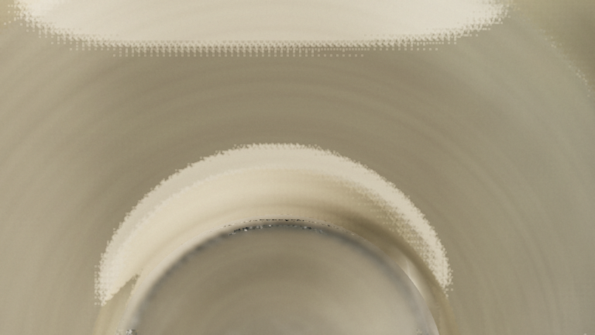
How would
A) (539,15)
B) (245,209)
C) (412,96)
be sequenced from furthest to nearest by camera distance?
(245,209)
(412,96)
(539,15)

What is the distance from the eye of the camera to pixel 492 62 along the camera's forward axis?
0.074m

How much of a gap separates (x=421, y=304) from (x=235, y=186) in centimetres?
3.3

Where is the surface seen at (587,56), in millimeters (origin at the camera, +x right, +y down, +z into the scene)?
(26, -10, 62)

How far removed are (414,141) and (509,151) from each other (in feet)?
0.054

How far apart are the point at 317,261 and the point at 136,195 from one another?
0.029 m

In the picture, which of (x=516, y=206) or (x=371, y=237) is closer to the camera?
(x=516, y=206)

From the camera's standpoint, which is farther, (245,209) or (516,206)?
(245,209)

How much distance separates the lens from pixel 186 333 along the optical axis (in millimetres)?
100

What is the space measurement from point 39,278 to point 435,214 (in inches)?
2.10

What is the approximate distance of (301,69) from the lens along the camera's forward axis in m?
0.091

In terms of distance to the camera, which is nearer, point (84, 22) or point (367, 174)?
point (84, 22)

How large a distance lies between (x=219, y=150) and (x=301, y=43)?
0.023m

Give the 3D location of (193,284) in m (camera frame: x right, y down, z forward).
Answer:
(-0.015, 0.017, 0.104)

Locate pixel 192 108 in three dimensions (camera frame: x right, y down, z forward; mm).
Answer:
(-14, -8, 94)

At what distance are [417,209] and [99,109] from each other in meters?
0.046

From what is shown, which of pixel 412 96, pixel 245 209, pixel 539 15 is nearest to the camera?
pixel 539 15

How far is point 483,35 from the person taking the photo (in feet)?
0.238

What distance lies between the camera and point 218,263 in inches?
4.15

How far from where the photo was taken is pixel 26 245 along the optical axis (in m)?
0.083

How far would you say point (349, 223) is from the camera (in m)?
0.108

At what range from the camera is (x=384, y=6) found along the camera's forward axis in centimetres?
7.8

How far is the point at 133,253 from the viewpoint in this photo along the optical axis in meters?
0.102
